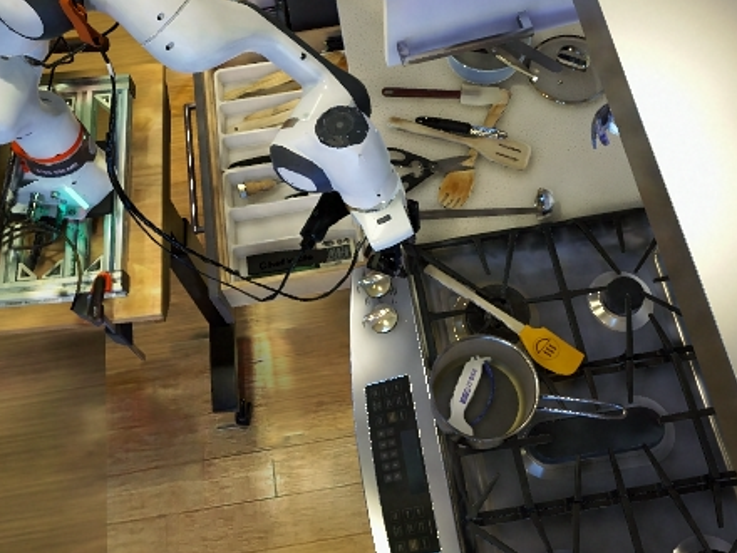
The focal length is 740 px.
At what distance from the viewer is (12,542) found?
2105mm

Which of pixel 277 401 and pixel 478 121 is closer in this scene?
pixel 478 121

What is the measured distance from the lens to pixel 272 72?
5.794 ft

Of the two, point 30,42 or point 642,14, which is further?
point 30,42

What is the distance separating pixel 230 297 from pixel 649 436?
0.830 m

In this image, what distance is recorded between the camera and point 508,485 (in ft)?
4.160

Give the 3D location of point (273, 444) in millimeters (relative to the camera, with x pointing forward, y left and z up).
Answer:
(2186, 281, -499)

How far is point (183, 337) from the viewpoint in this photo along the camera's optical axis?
2329 mm

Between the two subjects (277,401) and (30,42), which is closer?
(30,42)

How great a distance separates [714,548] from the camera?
1208mm

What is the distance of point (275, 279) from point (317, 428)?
2.785ft

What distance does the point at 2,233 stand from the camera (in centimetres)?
147.5

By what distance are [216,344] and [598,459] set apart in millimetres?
1229

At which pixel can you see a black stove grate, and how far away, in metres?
(436, 262), 1.352 metres

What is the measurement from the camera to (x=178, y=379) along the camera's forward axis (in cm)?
227.5

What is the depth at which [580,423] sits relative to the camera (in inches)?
49.78

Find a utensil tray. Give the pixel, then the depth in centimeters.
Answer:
(226, 109), 172.2 centimeters

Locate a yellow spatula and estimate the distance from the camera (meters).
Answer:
[545,352], 1.267 meters

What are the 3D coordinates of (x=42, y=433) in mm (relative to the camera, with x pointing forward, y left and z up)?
(2226, 994, -477)

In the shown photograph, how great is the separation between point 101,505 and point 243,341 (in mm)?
630
